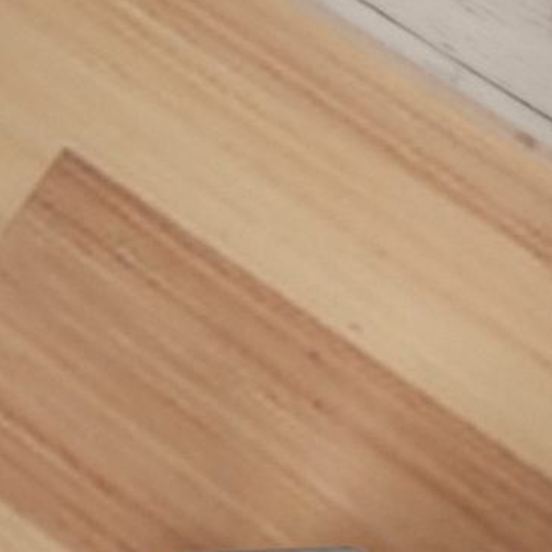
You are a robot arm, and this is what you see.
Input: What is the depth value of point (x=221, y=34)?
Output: Roughly 205 millimeters from the viewpoint.
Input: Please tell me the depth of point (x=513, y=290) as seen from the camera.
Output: The camera is 197 millimeters from point (x=513, y=290).
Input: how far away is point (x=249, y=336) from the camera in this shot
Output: Maybe 196 millimeters.
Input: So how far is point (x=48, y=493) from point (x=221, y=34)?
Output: They're about 93 millimeters apart.
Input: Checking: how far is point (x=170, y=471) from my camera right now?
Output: 192 millimeters, roughly.
